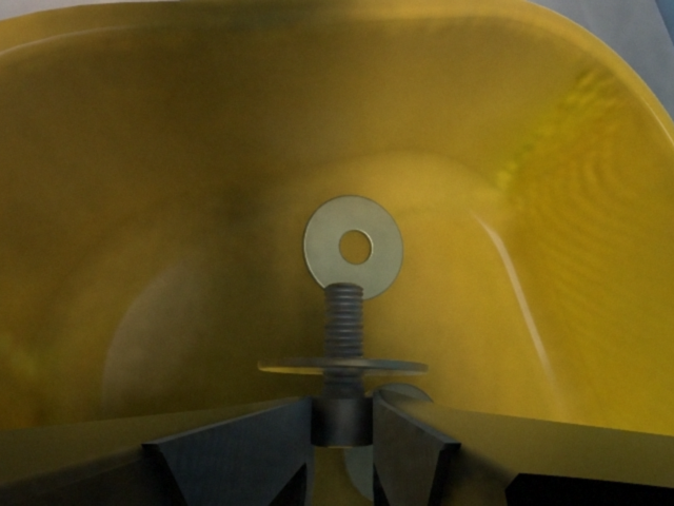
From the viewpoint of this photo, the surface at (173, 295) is 10 cm away.
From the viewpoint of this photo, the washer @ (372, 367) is 6 cm away.
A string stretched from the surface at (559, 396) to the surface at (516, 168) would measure 8 cm.
